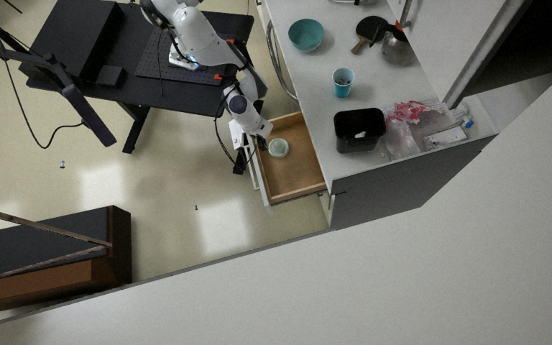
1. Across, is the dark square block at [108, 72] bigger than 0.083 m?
yes
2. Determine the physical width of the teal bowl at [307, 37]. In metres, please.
0.17
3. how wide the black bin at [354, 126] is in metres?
0.20
